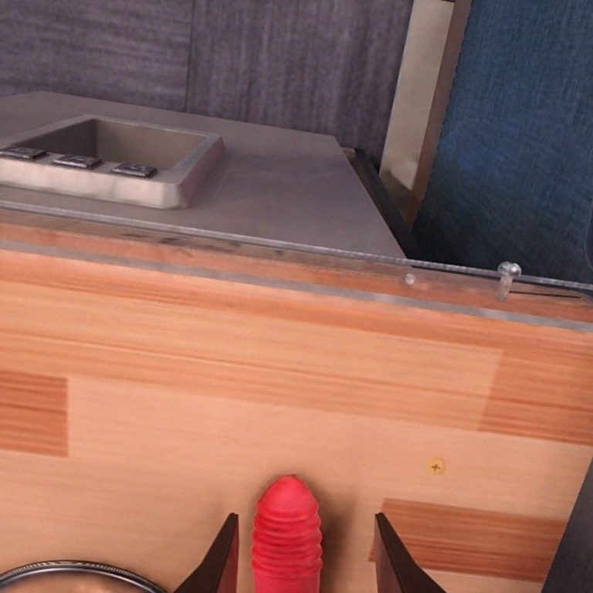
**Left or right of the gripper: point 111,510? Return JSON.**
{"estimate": "left"}

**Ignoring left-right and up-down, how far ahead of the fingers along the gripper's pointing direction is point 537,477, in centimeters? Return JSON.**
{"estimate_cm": 1.7}

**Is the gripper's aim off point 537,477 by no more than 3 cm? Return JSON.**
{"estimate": false}

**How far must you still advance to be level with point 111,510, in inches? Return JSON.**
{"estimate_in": 0.8}

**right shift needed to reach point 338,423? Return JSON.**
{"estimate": true}

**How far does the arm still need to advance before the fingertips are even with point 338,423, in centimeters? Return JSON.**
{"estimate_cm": 1.2}

